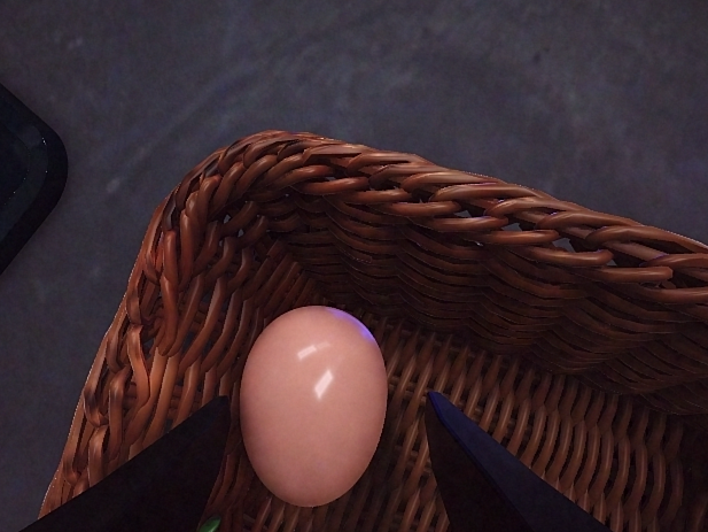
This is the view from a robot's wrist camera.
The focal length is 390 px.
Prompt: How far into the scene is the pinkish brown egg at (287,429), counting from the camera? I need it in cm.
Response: Approximately 9.5 centimetres.

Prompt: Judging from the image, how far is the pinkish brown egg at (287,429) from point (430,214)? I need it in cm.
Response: I'd say 6.2 centimetres.

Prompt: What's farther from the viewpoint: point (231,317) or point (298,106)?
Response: The farther one is point (298,106).

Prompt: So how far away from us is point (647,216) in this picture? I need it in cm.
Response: I'd estimate 14.2 centimetres.

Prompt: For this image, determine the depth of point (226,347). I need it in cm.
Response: Roughly 11.7 centimetres from the viewpoint.

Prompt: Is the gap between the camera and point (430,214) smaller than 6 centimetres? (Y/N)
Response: N

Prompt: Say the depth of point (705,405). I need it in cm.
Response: 10.7 centimetres.

